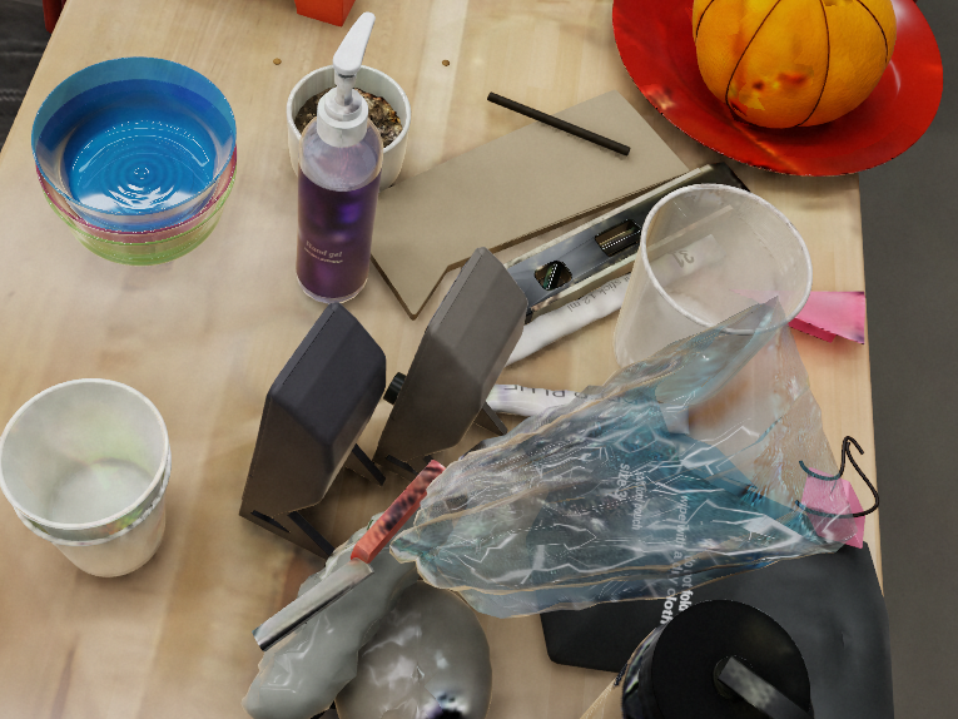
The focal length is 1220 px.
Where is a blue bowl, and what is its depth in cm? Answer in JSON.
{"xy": [113, 122], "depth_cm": 78.4}
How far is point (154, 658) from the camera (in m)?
0.65
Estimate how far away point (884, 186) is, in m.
2.18
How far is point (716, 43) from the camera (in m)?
0.84
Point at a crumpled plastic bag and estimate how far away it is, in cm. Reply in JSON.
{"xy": [741, 494], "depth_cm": 55.2}
